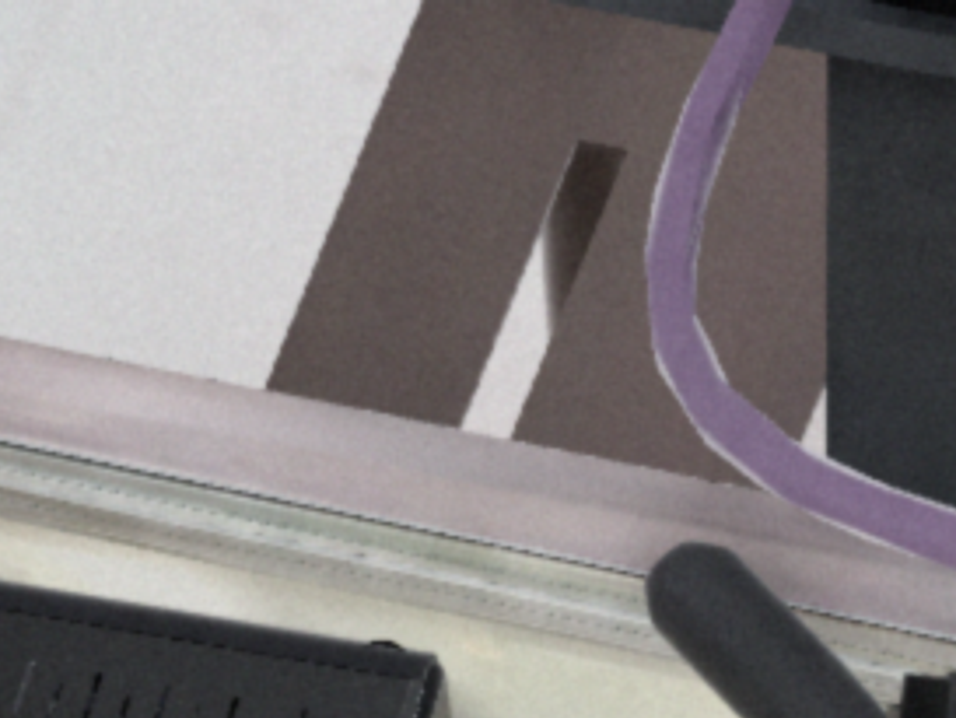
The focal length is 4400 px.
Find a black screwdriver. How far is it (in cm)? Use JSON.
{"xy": [772, 681], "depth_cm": 77.2}
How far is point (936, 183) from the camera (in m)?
0.928
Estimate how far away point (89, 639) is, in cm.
74.6
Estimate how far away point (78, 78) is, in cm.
186.2
